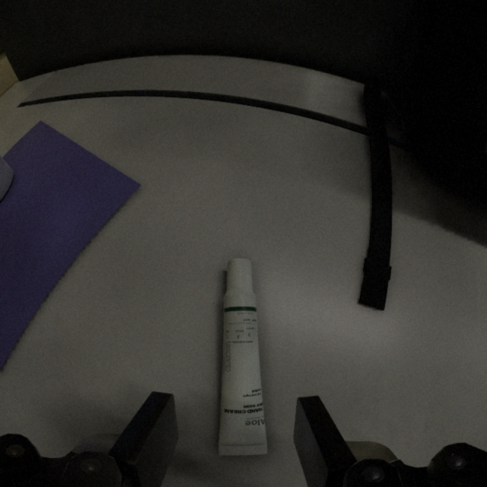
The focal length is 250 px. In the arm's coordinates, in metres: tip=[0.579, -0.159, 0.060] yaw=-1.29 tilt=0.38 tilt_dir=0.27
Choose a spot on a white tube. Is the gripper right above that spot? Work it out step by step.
White tube: at (237, 400)
Spot straight below the gripper: (238, 390)
Error right in the picture: about -0.002 m
Error up in the picture: about -0.007 m
Picture right, in the arm's axes = (cos(yaw), sin(yaw)) = (cos(-1.29), sin(-1.29)) = (0.277, -0.961)
Picture up, in the arm's axes = (-sin(yaw), cos(yaw)) = (0.961, 0.277)
Move = error right * picture right + error up * picture up = -0.002 * (0.277, -0.961) + (-0.007) * (0.961, 0.277) = (-0.007, 0.000) m
Goal = tip + move = (0.579, -0.159) + (-0.007, 0.000) = (0.572, -0.159) m
Length of the move = sqrt((-0.007)^2 + 0.000^2) = 0.007 m
Lined up (within 0.02 m)? 0.007 < 0.02, so yes
